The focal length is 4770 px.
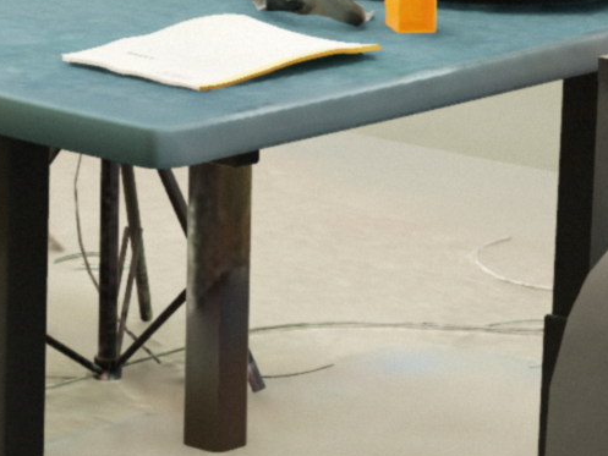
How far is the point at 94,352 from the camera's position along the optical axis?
5841mm

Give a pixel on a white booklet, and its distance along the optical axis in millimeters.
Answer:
[213,42], 3680 millimeters

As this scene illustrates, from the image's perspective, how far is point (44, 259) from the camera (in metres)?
3.820

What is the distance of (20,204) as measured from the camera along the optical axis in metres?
3.785

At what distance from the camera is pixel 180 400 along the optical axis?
5.642 metres

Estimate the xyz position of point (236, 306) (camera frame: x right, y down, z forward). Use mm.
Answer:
(-76, 89, 5408)

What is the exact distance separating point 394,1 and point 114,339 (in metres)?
1.967

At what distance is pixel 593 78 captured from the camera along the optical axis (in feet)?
14.519

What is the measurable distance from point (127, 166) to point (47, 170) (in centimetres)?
196.8

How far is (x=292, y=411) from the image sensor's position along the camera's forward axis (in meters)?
5.611

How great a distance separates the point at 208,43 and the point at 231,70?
0.083 meters

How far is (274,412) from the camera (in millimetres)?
5603

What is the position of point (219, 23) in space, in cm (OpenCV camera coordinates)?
(-6.6, -16.0, 373.4)

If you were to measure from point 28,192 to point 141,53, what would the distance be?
0.685 feet

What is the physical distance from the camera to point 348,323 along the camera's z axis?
598.5 cm
